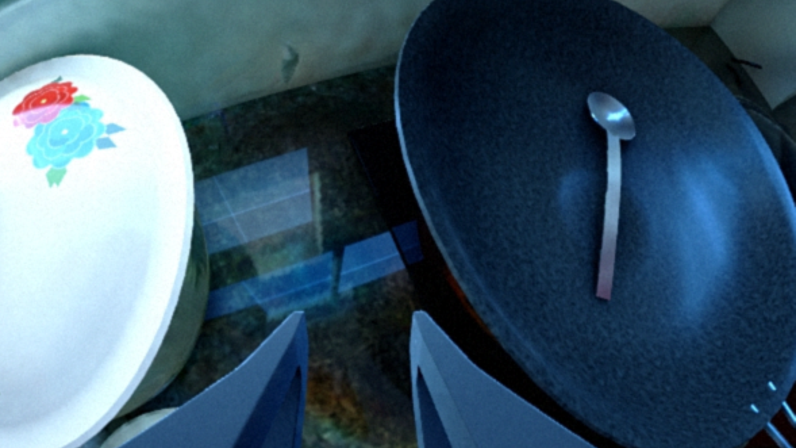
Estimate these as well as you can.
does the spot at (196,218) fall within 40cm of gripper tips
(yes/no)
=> Yes
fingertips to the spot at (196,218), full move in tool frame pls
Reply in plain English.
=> In the end effector's own frame, reaching the spot at (196,218) takes a move of 11.7cm left, 5.2cm down and 15.9cm forward.
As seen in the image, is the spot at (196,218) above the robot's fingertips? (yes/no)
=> Yes.
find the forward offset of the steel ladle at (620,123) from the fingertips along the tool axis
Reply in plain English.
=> The gripper's remaining advance to be level with the steel ladle is 23.2cm.
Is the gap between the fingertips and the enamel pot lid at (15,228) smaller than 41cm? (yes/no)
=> Yes
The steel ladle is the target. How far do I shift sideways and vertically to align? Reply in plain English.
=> Lining the jaws up with the steel ladle requires a translation of 23.7cm right and 0.4cm up.
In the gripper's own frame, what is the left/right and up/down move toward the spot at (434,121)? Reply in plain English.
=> The gripper is lined up with the spot at (434,121) once it moves 4.4cm right and 1.8cm up.
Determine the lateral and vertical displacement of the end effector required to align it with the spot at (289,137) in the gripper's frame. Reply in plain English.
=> The alignment correction needed for the spot at (289,137) in the gripper's frame is 6.7cm left and 3.1cm down.
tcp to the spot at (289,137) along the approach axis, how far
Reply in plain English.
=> Counting only the direction the gripper points, the spot at (289,137) is ahead of the jaw tips by 28.1cm.
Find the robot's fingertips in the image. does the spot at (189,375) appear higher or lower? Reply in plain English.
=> The spot at (189,375) is lower in the image.
